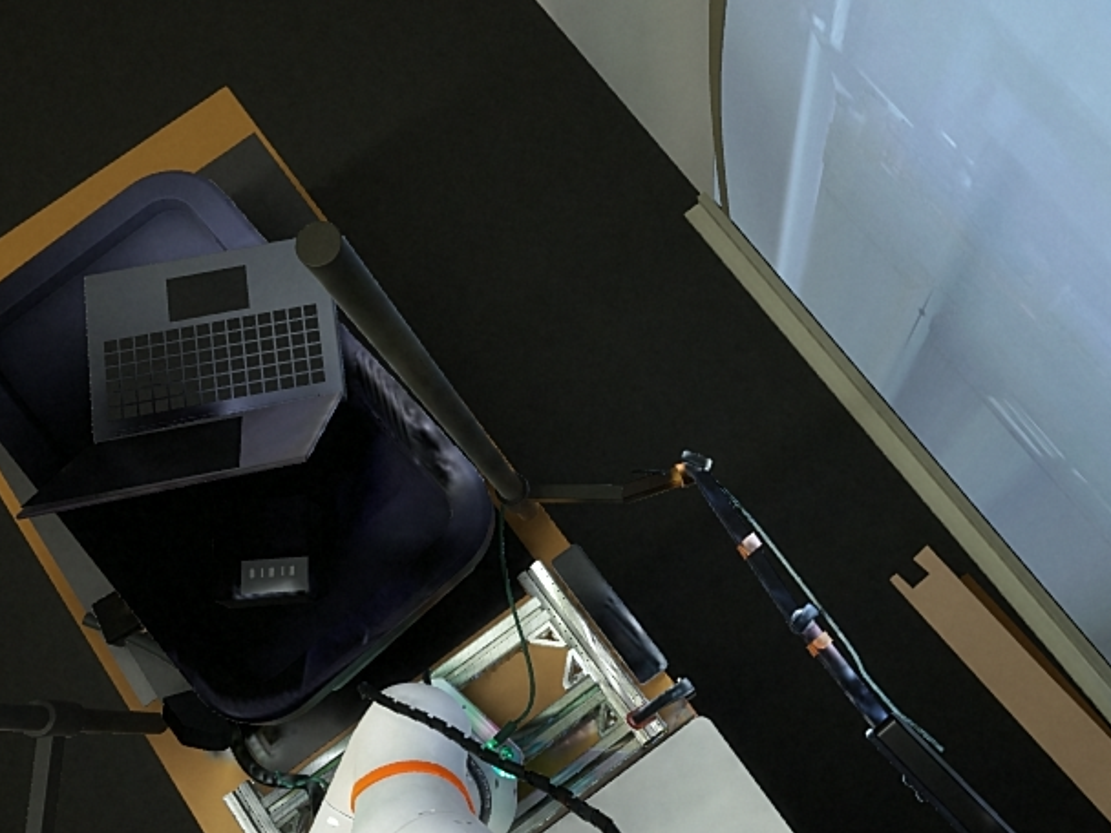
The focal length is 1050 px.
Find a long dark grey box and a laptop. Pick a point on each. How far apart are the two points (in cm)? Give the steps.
Long dark grey box: pixel (581, 579), depth ≈ 135.6 cm
Laptop: pixel (189, 404), depth ≈ 126.0 cm
Difference in the image plane ≈ 51.7 cm
Depth difference = 135.6 - 126.0 = 9.6 cm
Total distance = √(difference in the image plane² + depth difference²) = √(51.7² + 9.6²) = 52.6 cm
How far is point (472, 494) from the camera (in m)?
1.22
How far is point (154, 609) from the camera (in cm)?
119.1
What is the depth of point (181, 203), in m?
1.33
